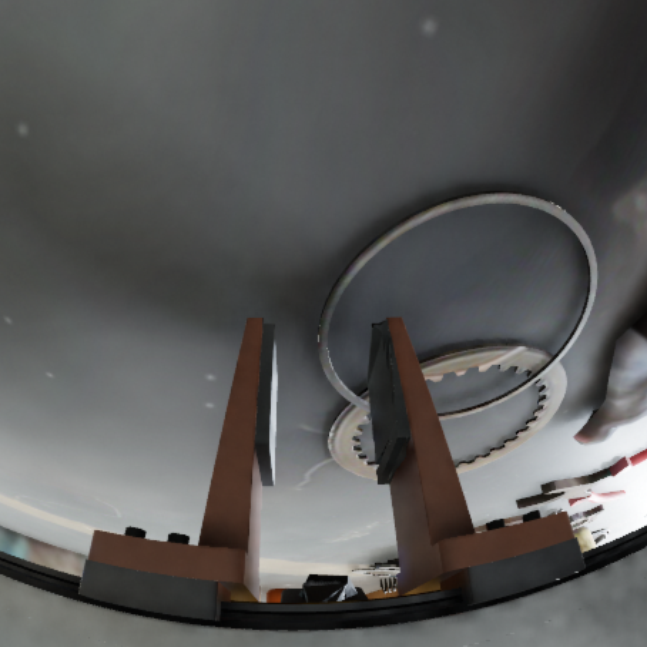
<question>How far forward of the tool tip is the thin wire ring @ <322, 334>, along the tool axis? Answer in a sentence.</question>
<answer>Ignoring sideways offset, the thin wire ring @ <322, 334> is ahead of the fingertips along the gripper's axis by 0.8 cm.</answer>
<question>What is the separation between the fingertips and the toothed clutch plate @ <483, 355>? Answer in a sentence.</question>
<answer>Measured from the fingertips, the toothed clutch plate @ <483, 355> is 6.1 cm away.</answer>
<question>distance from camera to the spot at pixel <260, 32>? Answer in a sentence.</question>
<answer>The distance from the camera to the spot at pixel <260, 32> comes out to 7.4 cm.</answer>
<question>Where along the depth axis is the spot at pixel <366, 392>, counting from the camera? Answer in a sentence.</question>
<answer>Looking through the camera, the spot at pixel <366, 392> is about 14.0 cm away.</answer>
